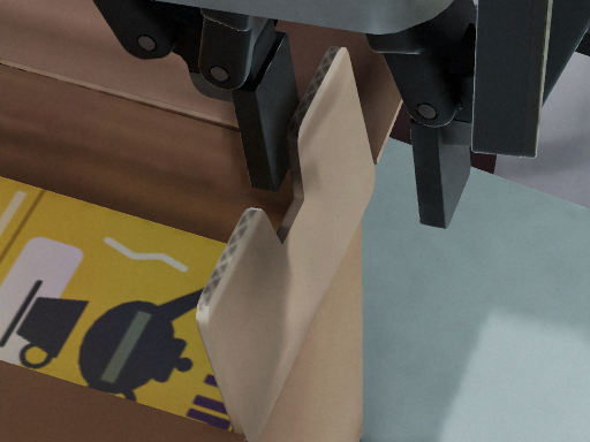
Q: Less than 1 meter from the camera: is that where the surface at (423, 83) is?
A: yes
Q: Camera distance of the surface at (339, 432)?
A: ~0.610 meters
Q: How far away does the surface at (209, 245) sit from the point where this was shot?
A: ~0.586 meters
Q: Camera-to-surface at (178, 302) range?
A: ~0.572 meters
Q: Give the depth of the surface at (165, 193) relative to the camera.
A: ~0.590 meters
Q: Range to the surface at (62, 175)?
A: ~0.603 meters
Q: Estimate depth: the surface at (161, 253).
A: ~0.584 meters
